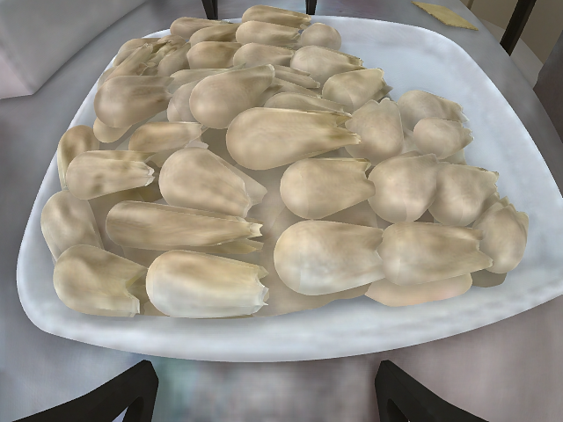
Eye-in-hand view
- What depth would a depth sensor at the camera report for the dumpling near (500, 229), in inches?
- 3.3in.
- What depth would a depth sensor at the camera report for the spot at (456, 69), in inches?
- 7.1in.
- What depth would a depth sensor at the camera report for the spot at (309, 182), in inches?
- 3.7in.
- What depth would a depth sensor at the camera report for the spot at (348, 128), in inches?
- 4.7in.
